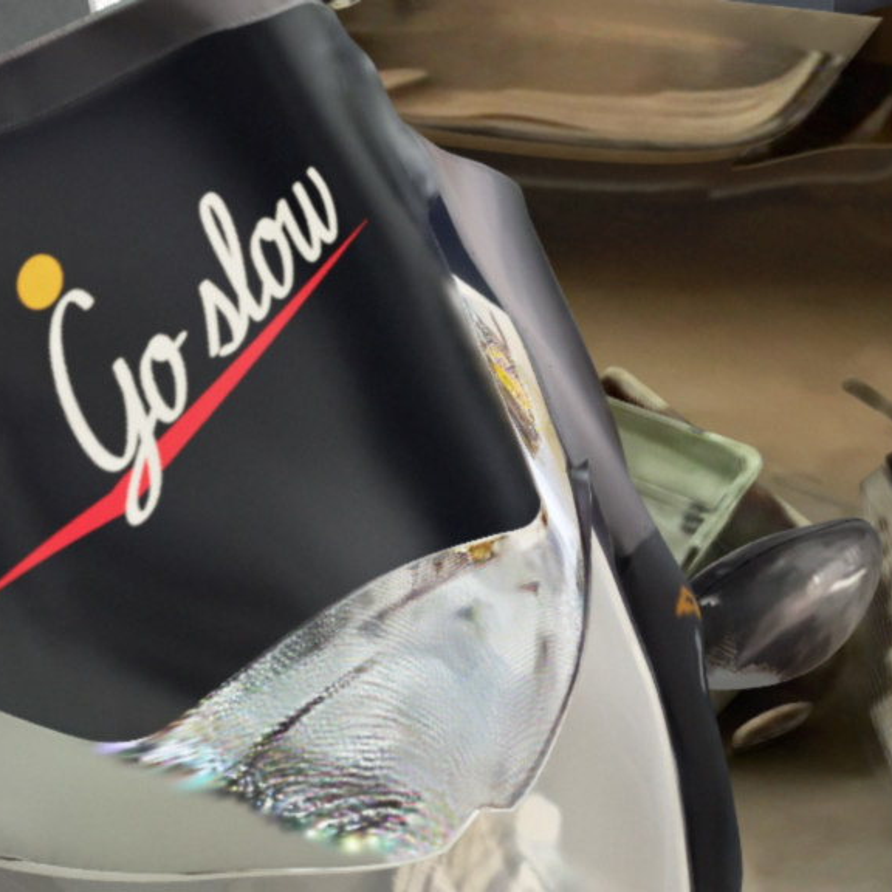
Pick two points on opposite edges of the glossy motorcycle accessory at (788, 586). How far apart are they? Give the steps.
Real size ≈ 5.6 cm
Endpoints: (776, 532), (808, 671)
Size in pixels = sqrt((808 - 776)^2 + (671 - 532)^2) = 143 px
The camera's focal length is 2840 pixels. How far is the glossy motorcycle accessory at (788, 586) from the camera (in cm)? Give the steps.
Distance from the camera = focal length * real size / size in pixels = 2840 * 5.6 / 143 = 111.2 cm
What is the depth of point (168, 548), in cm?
84.3
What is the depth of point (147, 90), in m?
0.898
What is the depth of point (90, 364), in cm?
85.1
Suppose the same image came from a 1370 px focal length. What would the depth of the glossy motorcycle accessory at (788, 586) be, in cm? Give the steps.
Distance from the camera = focal length * real size / size in pixels = 1370 * 5.6 / 143 = 53.7 cm
